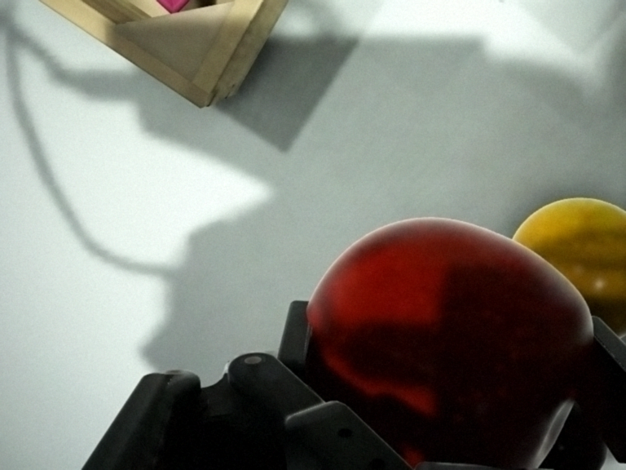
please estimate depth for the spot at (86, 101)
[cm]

26.4 centimetres.

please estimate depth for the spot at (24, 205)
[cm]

28.7 centimetres.

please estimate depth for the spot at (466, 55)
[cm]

23.8 centimetres.

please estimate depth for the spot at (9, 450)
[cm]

34.9 centimetres.

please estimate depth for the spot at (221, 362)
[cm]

30.8 centimetres.

